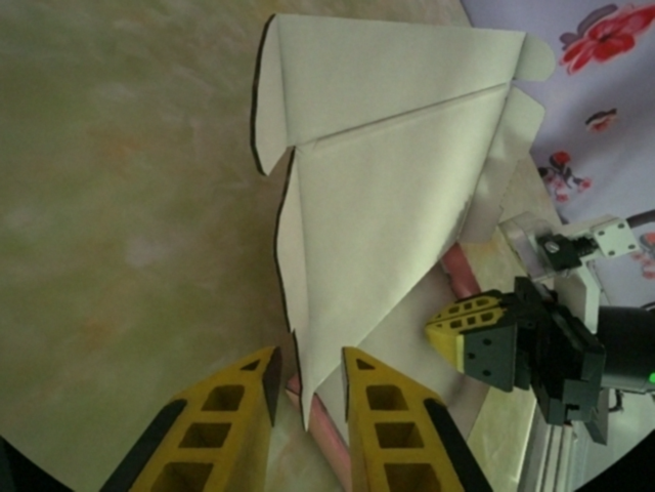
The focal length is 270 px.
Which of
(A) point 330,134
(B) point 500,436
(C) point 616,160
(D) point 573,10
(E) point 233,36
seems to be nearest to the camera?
(A) point 330,134

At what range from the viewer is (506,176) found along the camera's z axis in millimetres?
203

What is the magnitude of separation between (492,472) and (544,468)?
5.35 inches

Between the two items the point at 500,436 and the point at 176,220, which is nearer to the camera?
the point at 176,220

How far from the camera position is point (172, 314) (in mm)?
142

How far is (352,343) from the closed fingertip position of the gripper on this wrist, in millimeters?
58

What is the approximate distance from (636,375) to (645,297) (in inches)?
27.98

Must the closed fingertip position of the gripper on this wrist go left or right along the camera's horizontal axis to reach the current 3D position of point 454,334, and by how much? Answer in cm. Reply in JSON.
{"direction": "right", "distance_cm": 10.4}

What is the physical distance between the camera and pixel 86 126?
0.451 feet

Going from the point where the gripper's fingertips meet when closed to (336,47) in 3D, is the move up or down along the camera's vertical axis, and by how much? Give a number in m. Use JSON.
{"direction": "up", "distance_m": 0.088}

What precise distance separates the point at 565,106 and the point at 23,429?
81.9 centimetres

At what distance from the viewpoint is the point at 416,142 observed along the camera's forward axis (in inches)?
4.57

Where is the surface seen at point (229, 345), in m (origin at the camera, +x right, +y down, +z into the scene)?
(-0.056, 0.057, 0.155)

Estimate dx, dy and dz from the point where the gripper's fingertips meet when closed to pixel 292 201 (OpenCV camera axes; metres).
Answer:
(-0.003, -0.052, -0.041)

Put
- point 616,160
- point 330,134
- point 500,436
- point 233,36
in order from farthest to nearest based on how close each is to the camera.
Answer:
point 616,160 > point 500,436 > point 233,36 > point 330,134

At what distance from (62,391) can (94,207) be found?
8.3 cm

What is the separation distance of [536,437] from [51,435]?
0.482 m

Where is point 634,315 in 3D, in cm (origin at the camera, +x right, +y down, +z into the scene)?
(20.6, 4.6, 18.1)

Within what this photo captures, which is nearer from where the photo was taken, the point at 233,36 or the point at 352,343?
the point at 352,343

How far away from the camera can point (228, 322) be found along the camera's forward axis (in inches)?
6.19

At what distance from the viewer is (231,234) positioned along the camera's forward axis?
16.8 centimetres

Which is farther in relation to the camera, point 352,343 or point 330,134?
point 352,343

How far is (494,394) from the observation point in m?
0.297

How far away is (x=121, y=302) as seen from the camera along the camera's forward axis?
0.431ft

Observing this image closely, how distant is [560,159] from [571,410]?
0.620 meters

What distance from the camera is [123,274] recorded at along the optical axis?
5.28 inches

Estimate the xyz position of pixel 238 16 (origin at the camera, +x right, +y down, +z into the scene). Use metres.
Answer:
(-0.067, -0.173, 0.204)
